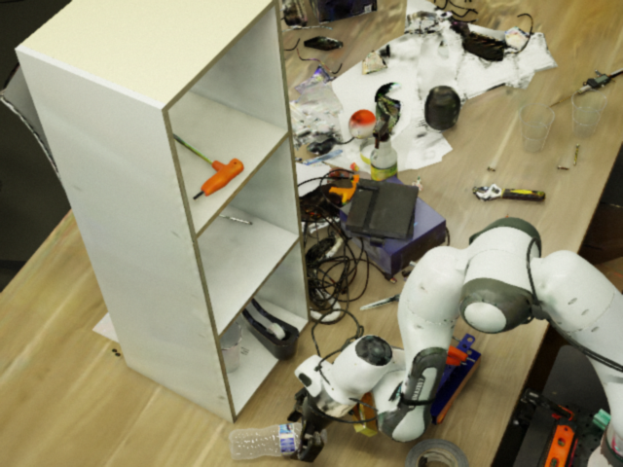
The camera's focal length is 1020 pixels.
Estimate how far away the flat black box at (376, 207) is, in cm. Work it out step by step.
Actual size: about 14.9 cm
Opposite edges: (351, 203), (413, 213)
Apparent size = sqrt((413 - 351)^2 + (213 - 203)^2) = 63 px
Distance = focal length * actual size / apparent size = 1020 * 14.9 / 63 = 241.2 cm
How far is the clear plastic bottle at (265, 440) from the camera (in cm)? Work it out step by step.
Actual size: about 5.5 cm
Opposite edges: (264, 428), (267, 455)
Apparent size = sqrt((267 - 264)^2 + (455 - 428)^2) = 27 px
Distance = focal length * actual size / apparent size = 1020 * 5.5 / 27 = 207.8 cm
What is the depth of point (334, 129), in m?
2.76
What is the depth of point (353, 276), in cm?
241.8
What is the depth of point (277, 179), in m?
2.01
